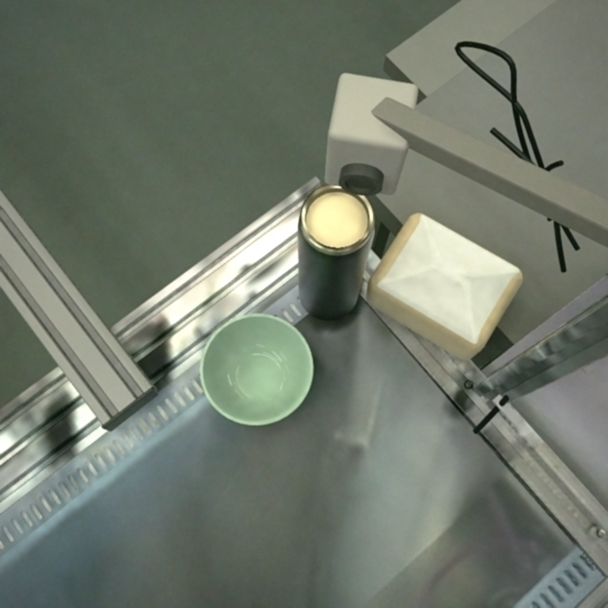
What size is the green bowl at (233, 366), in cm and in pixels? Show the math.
Real size ≈ 11.0 cm
Opposite edges: (199, 369), (313, 369)
Apparent size = 313 − 199 = 114 px
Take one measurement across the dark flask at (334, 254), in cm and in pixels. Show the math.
Real size ≈ 6.2 cm
Opposite edges: (297, 245), (366, 262)
Apparent size = √((366 − 297)² + (262 − 245)²) = 71 px
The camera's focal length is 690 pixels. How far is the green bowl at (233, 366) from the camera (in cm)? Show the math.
Depth = focal length × real size / apparent size = 690 × 11.0 / 114 = 66.6 cm
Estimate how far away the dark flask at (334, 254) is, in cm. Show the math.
Depth = focal length × real size / apparent size = 690 × 6.2 / 71 = 60.3 cm
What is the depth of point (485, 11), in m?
0.837
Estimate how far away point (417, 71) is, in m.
0.813
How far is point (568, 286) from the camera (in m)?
0.738
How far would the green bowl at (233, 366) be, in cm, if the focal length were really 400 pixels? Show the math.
Depth = focal length × real size / apparent size = 400 × 11.0 / 114 = 38.6 cm
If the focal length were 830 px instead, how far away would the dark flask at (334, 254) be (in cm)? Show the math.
Depth = focal length × real size / apparent size = 830 × 6.2 / 71 = 72.5 cm
